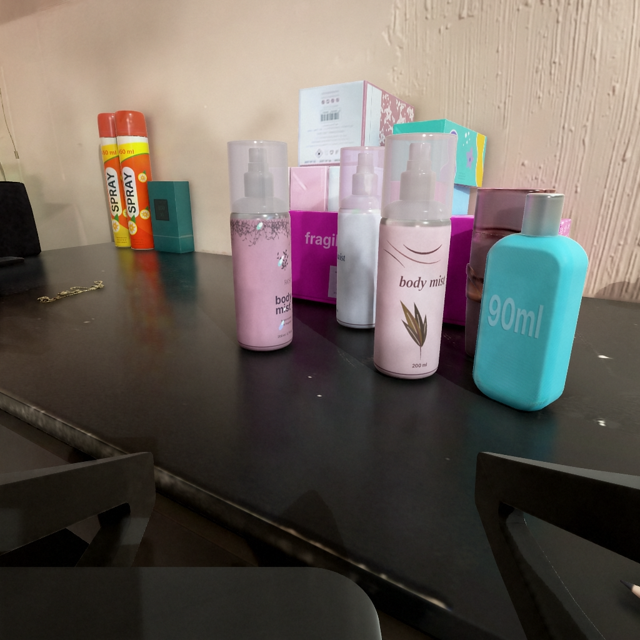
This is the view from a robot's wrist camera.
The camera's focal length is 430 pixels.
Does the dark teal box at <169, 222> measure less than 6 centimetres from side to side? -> no
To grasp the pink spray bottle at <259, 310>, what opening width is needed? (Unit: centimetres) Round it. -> 5 centimetres
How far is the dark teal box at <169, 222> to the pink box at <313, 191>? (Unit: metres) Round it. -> 0.48 metres
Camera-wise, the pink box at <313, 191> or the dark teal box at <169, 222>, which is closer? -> the pink box
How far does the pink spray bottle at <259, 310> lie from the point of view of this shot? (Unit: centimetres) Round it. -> 37 centimetres
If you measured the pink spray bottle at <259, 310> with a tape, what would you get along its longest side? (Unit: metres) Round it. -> 0.12 metres
